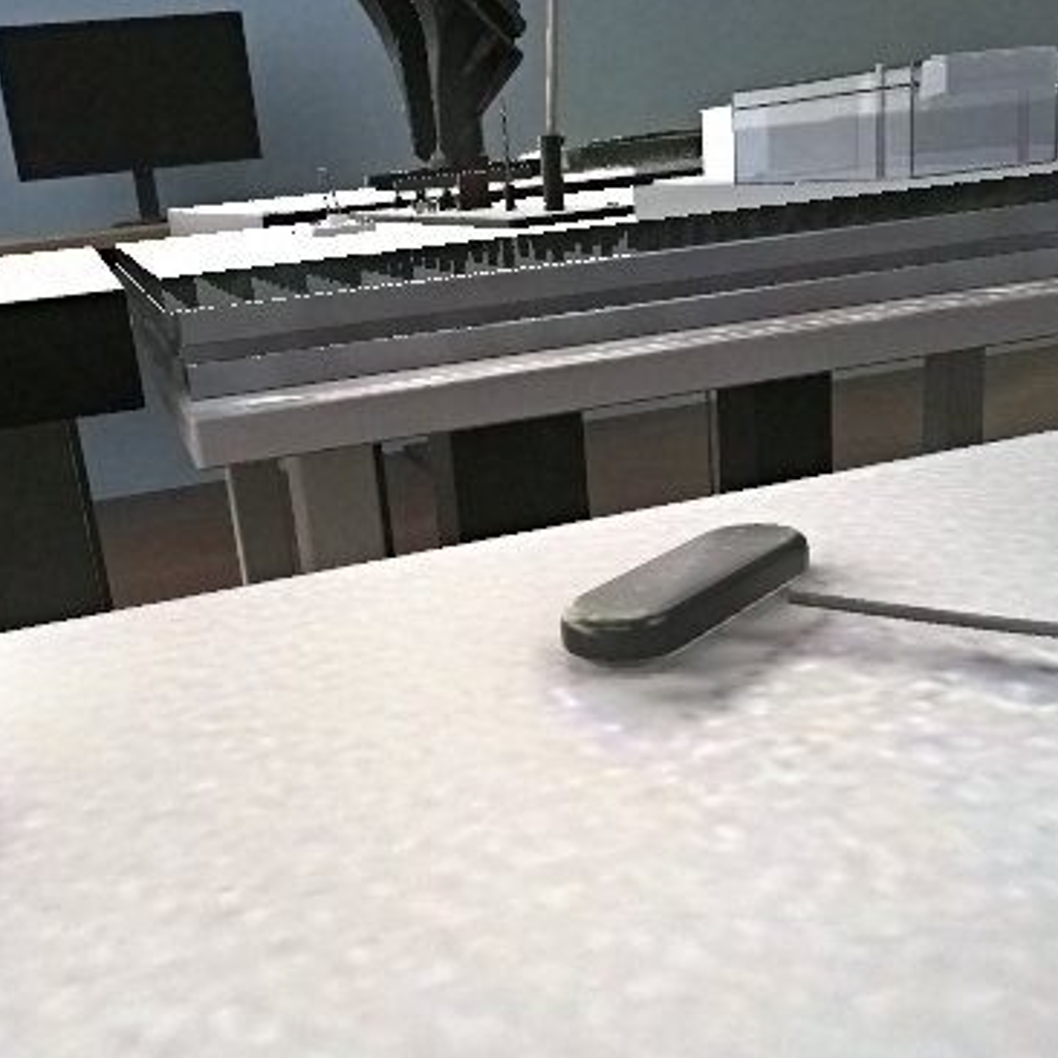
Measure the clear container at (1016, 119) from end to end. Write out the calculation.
True size ~ 20.9 cm
Edge pixels: (734, 134), (1057, 105)
Size in pixels = sqrt((1057 - 734)**2 + (134 - 105)**2) = 324 px
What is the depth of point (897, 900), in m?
0.16
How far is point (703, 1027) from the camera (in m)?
0.14
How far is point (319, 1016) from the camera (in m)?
0.15
